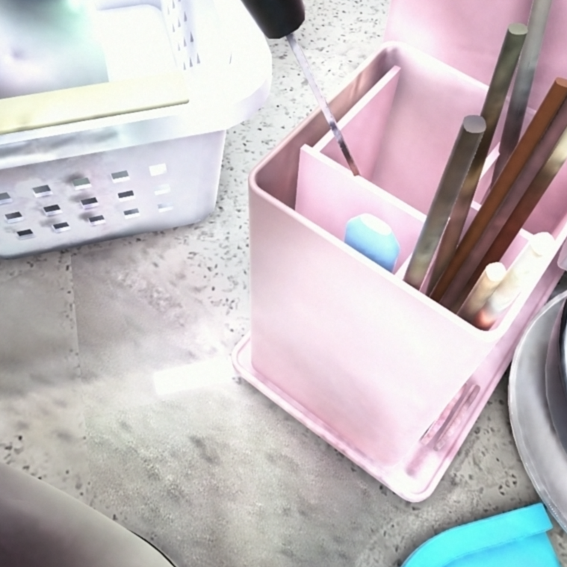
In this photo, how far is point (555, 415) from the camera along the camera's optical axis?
0.30m

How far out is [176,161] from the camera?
0.34 meters

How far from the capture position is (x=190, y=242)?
0.40m

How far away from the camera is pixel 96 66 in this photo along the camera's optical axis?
12.83 inches

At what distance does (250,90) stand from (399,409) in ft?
0.53

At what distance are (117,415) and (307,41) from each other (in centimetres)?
33.7

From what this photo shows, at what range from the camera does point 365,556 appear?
1.023 feet

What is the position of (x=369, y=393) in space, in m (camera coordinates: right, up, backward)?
(0.037, -0.048, -0.267)

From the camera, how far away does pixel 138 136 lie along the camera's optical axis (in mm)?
286

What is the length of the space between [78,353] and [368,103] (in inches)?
8.75

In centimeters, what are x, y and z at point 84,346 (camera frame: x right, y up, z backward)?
(-11.8, -3.8, -36.2)

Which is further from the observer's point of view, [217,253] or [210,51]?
[217,253]

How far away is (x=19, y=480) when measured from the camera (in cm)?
13.8

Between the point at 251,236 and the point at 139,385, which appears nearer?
the point at 251,236

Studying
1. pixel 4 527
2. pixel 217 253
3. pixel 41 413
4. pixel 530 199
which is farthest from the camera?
pixel 217 253

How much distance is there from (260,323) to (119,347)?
113mm

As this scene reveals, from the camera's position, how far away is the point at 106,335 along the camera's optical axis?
0.37 meters
